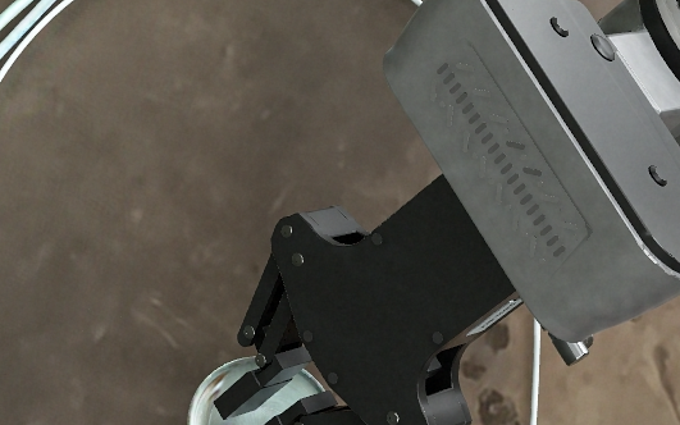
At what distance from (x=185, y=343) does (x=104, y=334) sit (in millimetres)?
31

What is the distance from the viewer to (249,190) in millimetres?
751

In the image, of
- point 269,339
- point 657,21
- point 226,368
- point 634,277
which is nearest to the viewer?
point 634,277

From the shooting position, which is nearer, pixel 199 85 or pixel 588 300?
pixel 588 300

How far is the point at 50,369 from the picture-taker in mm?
721

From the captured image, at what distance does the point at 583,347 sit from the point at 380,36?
0.242m

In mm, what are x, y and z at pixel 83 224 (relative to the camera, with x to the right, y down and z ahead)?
(-100, 5, 741)

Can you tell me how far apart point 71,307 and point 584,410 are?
0.662ft

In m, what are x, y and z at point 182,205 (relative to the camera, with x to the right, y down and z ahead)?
(-0.062, -0.003, 0.747)

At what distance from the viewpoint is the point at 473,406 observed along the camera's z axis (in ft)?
2.395

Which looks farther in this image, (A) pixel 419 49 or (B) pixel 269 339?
(B) pixel 269 339

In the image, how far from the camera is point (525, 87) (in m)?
0.455

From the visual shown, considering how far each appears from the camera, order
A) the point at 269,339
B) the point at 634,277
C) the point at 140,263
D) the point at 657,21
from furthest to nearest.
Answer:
1. the point at 140,263
2. the point at 269,339
3. the point at 657,21
4. the point at 634,277

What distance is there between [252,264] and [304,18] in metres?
0.107

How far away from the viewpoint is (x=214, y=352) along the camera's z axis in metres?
0.728

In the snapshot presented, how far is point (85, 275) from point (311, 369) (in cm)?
9.5

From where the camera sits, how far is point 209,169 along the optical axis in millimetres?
752

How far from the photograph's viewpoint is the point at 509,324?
2.433 feet

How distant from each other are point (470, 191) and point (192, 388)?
0.278 meters

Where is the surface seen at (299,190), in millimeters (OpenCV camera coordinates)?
(-16, -9, 752)

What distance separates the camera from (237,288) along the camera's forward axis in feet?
2.419

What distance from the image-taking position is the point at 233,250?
742mm
